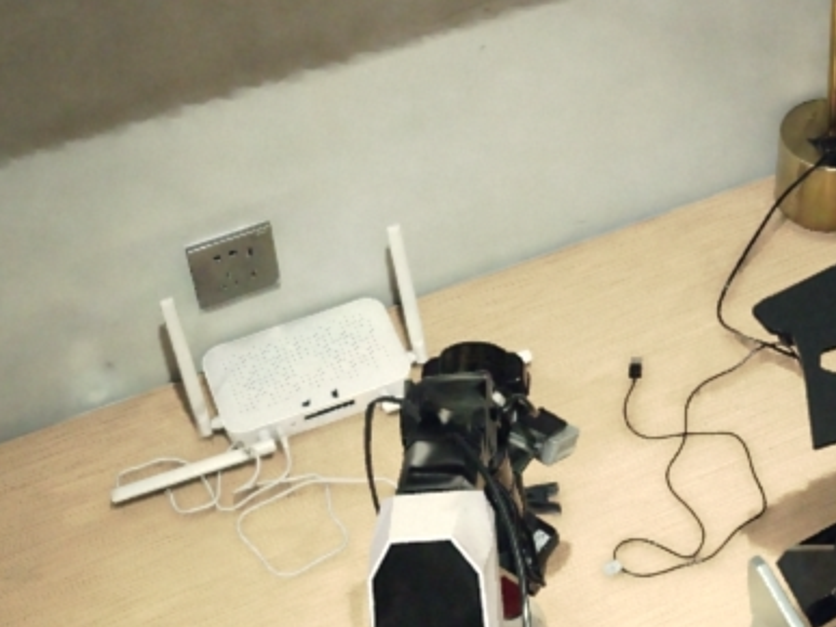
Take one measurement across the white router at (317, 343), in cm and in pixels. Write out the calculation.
True span ≈ 24.2 cm
Edges: (186, 387), (416, 310)
Span in pixels = √((416 - 186)² + (387 - 310)²) = 243 px
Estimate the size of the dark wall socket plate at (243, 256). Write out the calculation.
True span ≈ 8.6 cm
Edges: (192, 277), (276, 249)
Span in pixels = √((276 - 192)² + (277 - 249)²) = 89 px
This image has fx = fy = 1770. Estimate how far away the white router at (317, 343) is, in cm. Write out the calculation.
Depth = focal length × true span / span in pixels = 1770 × 24.2 / 243 = 176.3 cm
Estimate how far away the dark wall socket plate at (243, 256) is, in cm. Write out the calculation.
Depth = focal length × true span / span in pixels = 1770 × 8.6 / 89 = 171.0 cm
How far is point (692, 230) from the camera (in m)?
2.020
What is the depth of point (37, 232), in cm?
165.1
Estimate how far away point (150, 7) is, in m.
1.545
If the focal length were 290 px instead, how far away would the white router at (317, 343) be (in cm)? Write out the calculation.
Depth = focal length × true span / span in pixels = 290 × 24.2 / 243 = 28.9 cm
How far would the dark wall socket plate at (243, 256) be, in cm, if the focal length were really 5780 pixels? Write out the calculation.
Depth = focal length × true span / span in pixels = 5780 × 8.6 / 89 = 558.5 cm
